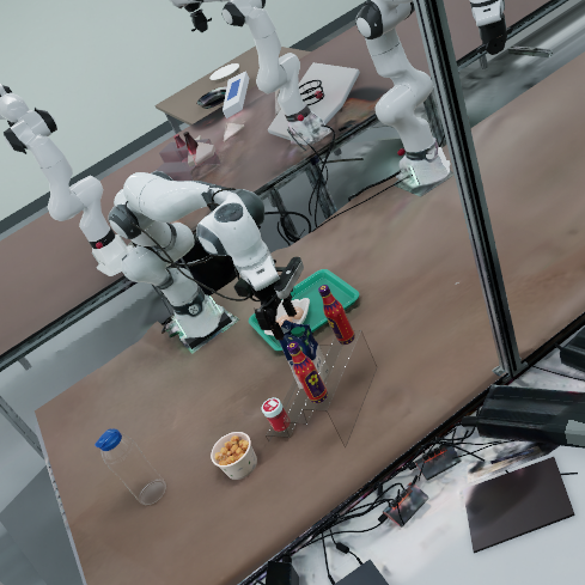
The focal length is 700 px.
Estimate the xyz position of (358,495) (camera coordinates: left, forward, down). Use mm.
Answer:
(-158, 1689, 489)

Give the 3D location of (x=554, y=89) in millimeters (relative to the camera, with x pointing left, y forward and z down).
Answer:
(-1065, 2860, -827)

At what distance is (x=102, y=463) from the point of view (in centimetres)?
214.7

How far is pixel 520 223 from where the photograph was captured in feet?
7.428

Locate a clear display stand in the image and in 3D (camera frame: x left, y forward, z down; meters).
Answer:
(351, 361), at (-0.155, 1.861, 0.184)

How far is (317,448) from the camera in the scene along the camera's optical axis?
73.12 inches

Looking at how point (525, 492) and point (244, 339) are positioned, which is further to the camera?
point (244, 339)

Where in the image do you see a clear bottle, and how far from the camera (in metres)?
(128, 468), 1.842 metres

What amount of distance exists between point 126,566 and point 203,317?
873 mm

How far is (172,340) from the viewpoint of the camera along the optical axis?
2.520m

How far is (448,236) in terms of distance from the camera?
2.362 meters

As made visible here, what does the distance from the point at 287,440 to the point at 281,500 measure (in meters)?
0.193

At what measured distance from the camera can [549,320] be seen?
1888 millimetres

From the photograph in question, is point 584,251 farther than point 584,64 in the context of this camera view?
No

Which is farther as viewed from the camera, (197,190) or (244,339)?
(244,339)

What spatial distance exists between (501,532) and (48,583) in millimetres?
2119

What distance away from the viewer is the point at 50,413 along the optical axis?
96.94 inches

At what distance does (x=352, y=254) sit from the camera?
2502 mm

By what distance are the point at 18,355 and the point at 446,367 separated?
1.919 meters
